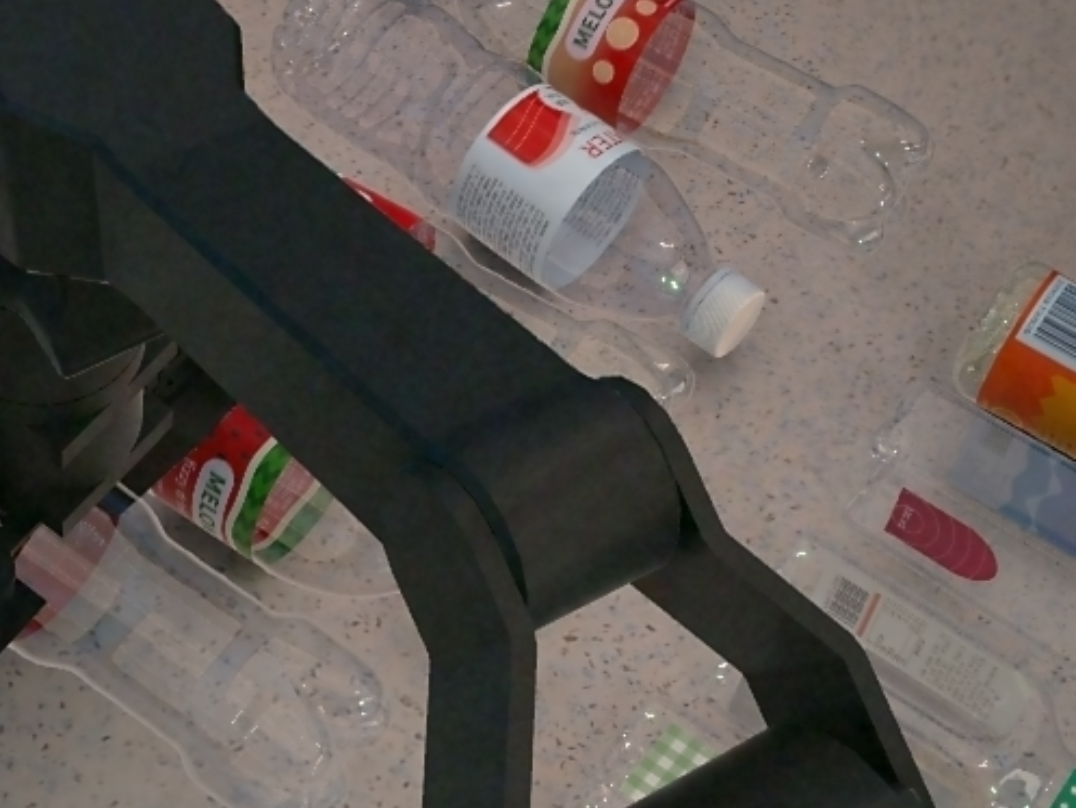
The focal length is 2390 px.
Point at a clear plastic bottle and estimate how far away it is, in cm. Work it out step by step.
Location: (538, 139)
Opposite edges: (450, 218), (548, 84)
Size in the image = sqrt((548 - 450)**2 + (218 - 84)**2) = 166 px
Real size ~ 6.4 cm
Depth = focal length * real size / size in the image = 2390 * 6.4 / 166 = 92.1 cm
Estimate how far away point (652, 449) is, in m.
0.43
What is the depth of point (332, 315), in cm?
46.1
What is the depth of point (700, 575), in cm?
44.5
